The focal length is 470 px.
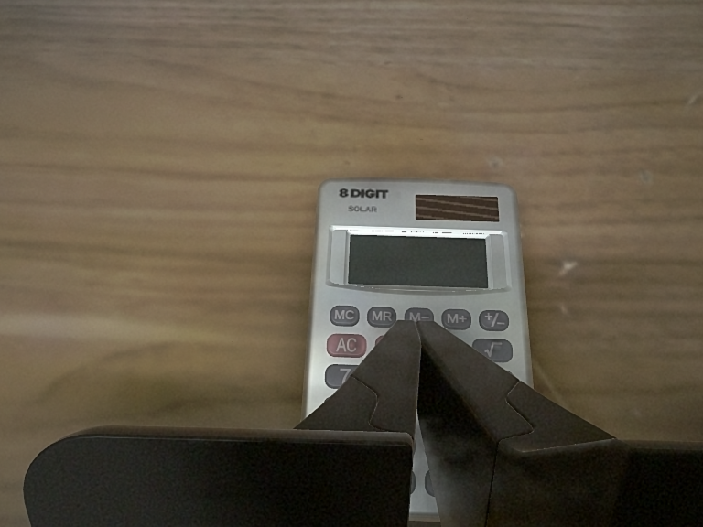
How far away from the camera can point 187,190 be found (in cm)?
14.4

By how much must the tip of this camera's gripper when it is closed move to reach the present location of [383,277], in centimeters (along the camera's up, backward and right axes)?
(1.4, -1.8, -0.5)

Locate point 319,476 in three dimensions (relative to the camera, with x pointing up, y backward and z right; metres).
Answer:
(-0.015, -0.034, -0.002)

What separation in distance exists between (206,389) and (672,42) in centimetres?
18.5

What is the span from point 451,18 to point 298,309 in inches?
4.51

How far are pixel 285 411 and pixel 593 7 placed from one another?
0.17m

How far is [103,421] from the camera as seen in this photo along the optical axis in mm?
122

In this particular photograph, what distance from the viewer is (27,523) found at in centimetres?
11.4

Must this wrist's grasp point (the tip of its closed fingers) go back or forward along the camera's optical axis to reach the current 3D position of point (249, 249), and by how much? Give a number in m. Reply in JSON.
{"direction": "forward", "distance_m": 0.028}

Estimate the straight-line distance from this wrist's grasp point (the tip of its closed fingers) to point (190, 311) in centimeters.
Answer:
6.2

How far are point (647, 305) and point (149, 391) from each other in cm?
13.5

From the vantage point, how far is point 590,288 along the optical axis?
5.14 inches

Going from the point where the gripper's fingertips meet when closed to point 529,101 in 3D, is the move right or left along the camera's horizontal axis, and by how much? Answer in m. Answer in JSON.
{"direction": "right", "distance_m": 0.044}

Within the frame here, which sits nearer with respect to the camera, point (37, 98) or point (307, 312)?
point (307, 312)

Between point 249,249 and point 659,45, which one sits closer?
point 249,249

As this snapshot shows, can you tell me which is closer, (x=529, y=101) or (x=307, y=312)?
(x=307, y=312)

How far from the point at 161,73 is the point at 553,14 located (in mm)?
135

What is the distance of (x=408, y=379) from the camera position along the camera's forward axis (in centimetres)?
7.3

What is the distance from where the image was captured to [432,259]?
12.8 cm

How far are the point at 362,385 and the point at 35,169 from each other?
13.3 centimetres

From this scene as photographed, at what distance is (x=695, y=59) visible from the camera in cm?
15.6

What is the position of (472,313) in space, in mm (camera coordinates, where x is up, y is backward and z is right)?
(-13, -122, 31)

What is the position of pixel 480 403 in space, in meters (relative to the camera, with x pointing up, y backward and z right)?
(-0.019, -0.065, 0.018)

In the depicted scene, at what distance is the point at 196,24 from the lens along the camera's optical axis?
6.52 inches

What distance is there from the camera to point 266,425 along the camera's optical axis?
0.395 feet
